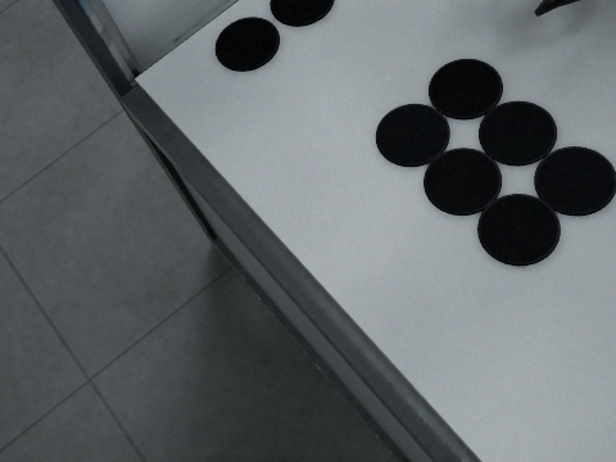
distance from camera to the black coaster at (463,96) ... 1.36 m
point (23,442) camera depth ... 2.04 m
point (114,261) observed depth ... 2.21 m
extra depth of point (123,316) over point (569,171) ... 0.86 m
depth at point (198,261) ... 2.17 m
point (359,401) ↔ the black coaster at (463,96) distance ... 0.70 m
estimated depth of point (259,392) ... 1.99 m
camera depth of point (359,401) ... 1.77 m
